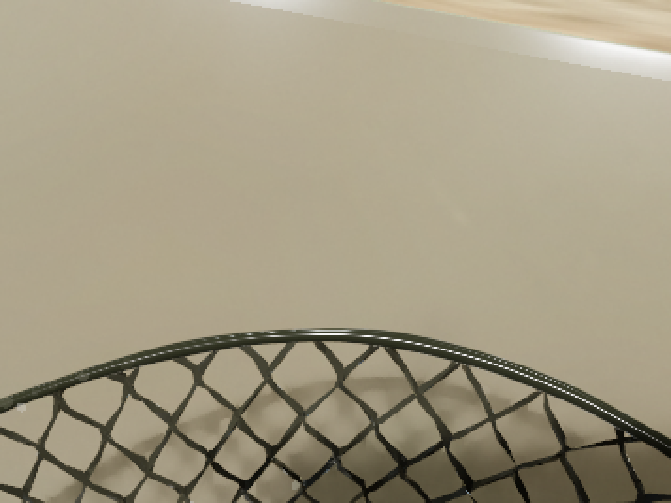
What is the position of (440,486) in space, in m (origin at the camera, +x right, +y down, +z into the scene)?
(0.027, 0.061, 0.254)

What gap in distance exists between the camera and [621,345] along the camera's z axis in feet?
0.900

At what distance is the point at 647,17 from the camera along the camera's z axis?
61.25 inches

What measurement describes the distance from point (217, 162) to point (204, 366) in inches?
6.01

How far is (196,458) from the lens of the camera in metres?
0.257

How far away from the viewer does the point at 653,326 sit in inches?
10.91

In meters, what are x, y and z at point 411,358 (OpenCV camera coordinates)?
(0.021, 0.030, 0.272)

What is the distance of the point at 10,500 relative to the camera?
251mm

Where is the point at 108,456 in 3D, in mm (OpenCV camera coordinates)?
(-61, 55, 257)

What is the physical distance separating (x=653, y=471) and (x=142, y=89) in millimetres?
195

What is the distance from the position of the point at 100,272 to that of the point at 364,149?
9.1cm

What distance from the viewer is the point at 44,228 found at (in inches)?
11.53

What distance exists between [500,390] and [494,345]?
0.013 m

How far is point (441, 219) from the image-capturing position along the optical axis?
0.967ft

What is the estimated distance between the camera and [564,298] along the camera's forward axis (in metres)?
0.282

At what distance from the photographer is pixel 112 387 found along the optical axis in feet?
0.877

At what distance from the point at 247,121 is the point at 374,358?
92mm
